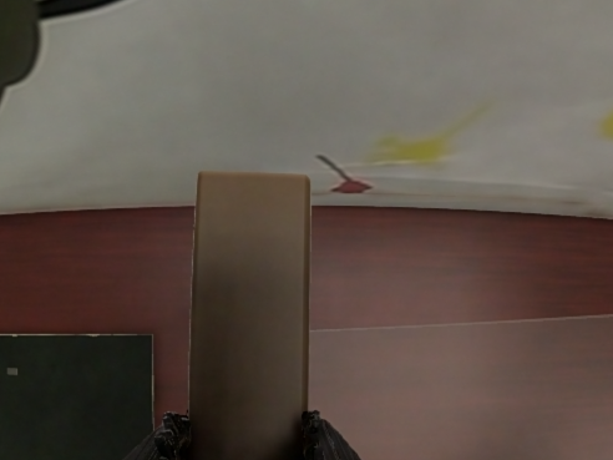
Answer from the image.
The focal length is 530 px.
What's the distance to pixel (6, 59) from the camera position?
1) 0.17 m
2) 0.08 m

1)

Can you tell how far pixel (558, 308) is from the camera?
1) 0.34 m
2) 0.22 m

1)

Less than 0.6 m from the camera: is that where pixel (379, 237) is?
1) No
2) Yes

2)

Which is closer: pixel (171, 431), pixel (596, 167)?
1) pixel (171, 431)
2) pixel (596, 167)

1)

Is pixel (581, 244) nearer the camera than pixel (318, 146) is?
1) No
2) Yes

1)

